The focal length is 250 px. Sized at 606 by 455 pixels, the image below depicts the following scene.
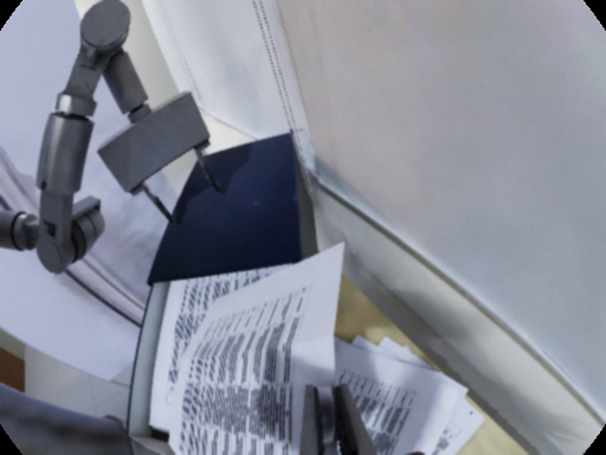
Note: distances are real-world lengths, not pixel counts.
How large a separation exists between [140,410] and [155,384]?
0.050m

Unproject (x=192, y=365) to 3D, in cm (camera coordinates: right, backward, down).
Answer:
(-12.3, -22.9, 15.4)

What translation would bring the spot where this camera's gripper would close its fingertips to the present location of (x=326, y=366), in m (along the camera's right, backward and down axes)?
(0.002, -0.024, -0.009)

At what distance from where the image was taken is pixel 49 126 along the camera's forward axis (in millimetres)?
162

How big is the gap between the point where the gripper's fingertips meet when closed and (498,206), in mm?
253

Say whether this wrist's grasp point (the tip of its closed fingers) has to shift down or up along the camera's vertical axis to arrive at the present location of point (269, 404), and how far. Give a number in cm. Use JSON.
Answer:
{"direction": "down", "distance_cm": 3.1}

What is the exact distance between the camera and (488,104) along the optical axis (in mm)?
163

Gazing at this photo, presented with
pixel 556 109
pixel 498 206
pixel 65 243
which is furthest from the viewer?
pixel 65 243

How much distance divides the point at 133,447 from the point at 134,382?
0.235 metres

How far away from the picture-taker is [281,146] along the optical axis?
0.536m

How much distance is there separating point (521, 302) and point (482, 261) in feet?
0.280

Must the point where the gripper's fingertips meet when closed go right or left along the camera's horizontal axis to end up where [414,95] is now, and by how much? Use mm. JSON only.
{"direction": "right", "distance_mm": 111}

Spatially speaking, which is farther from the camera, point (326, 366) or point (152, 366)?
point (152, 366)

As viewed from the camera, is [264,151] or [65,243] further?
[264,151]

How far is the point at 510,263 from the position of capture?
22.8cm

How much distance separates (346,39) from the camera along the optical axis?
24.9cm

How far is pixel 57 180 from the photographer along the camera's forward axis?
19.0cm

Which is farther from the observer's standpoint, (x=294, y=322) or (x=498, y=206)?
(x=498, y=206)

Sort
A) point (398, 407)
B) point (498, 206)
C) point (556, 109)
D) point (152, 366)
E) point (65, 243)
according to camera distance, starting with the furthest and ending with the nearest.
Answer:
point (398, 407) > point (152, 366) > point (65, 243) > point (498, 206) > point (556, 109)

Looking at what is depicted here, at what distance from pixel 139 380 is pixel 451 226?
0.487 m

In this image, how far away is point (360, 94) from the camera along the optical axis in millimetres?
298

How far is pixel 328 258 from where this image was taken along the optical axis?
23.8 cm

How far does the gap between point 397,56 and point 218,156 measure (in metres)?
0.482

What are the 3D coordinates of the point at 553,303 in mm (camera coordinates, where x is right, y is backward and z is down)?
(302, -180, 92)

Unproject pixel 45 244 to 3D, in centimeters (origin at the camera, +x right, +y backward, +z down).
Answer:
(-36.3, -21.5, 2.4)

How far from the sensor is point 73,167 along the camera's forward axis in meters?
0.206

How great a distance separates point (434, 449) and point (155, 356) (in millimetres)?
512
